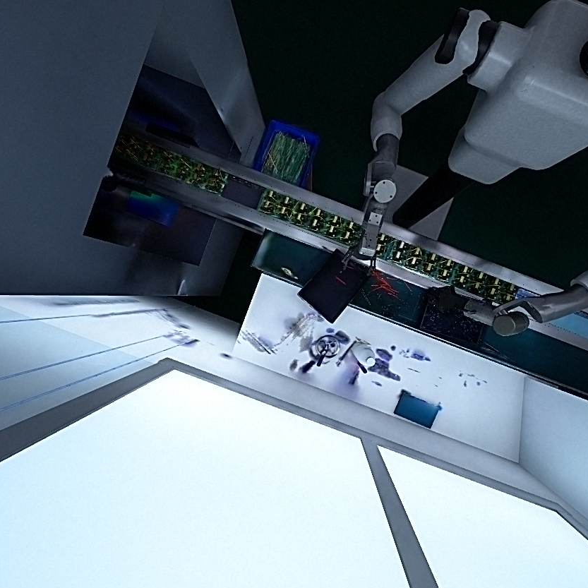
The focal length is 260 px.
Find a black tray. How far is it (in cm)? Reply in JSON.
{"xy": [316, 291], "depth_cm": 100.2}
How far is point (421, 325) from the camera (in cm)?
103.5
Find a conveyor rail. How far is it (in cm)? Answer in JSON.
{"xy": [237, 212], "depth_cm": 103.4}
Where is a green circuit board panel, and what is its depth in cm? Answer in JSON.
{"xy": [454, 271], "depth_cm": 105.3}
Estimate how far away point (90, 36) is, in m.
0.512
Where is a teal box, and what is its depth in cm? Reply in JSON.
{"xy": [405, 407], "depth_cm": 112.2}
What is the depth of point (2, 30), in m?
0.400
